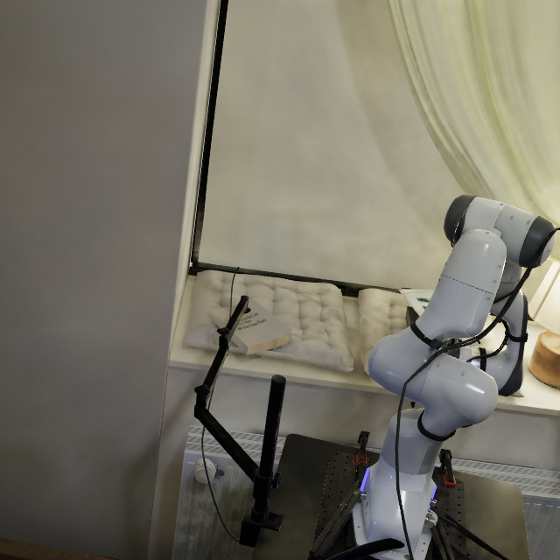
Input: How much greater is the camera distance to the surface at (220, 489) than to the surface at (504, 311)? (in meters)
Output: 0.65 metres
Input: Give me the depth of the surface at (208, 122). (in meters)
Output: 2.39 metres
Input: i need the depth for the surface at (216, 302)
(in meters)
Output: 2.39 metres
